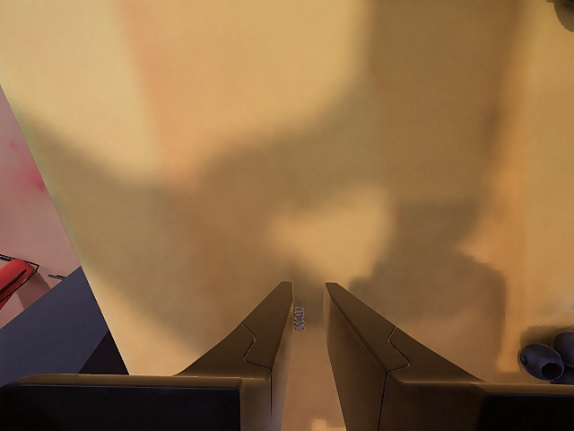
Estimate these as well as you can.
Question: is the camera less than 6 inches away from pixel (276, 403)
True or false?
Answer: True.

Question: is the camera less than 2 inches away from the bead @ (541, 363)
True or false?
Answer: False.

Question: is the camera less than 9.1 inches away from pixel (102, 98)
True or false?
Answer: True.

